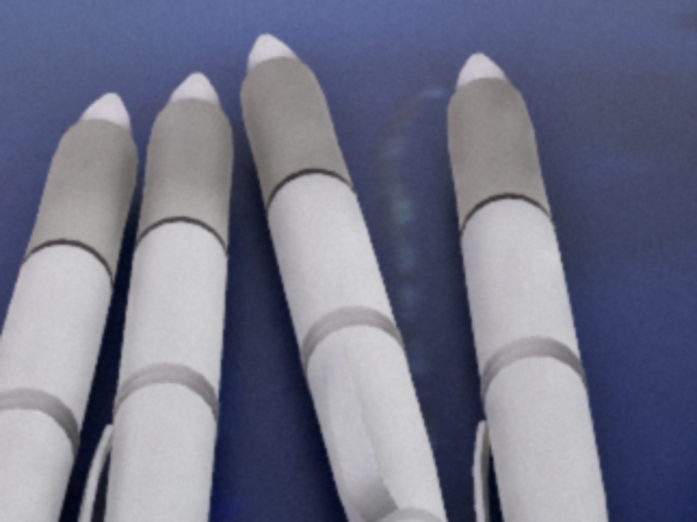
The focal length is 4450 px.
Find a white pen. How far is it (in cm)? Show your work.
Location: (163, 319)
Edges: (95, 451), (212, 470)
Span in pixels = sqrt((212 - 95)^2 + (470 - 451)^2) = 119 px
Physical span ≈ 1.3 cm
Depth = focal length * physical span / span in pixels = 4450 * 1.3 / 119 = 48.6 cm
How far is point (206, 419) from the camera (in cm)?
49.7
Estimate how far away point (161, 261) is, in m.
0.526
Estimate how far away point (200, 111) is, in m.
0.564
